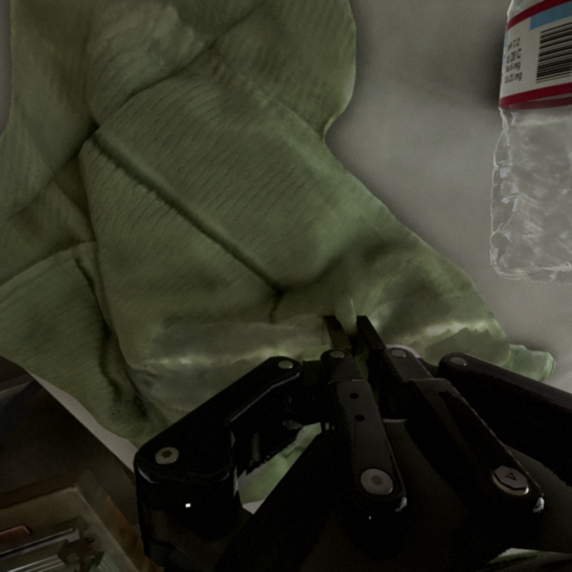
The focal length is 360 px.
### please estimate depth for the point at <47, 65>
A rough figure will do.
18 centimetres

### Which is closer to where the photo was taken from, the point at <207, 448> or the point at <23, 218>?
the point at <207, 448>

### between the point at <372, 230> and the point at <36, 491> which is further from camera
the point at <36, 491>

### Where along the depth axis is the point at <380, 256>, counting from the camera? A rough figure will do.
19 centimetres

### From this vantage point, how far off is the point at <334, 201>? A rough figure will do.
18 centimetres

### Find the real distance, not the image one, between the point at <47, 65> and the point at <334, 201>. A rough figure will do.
16 centimetres

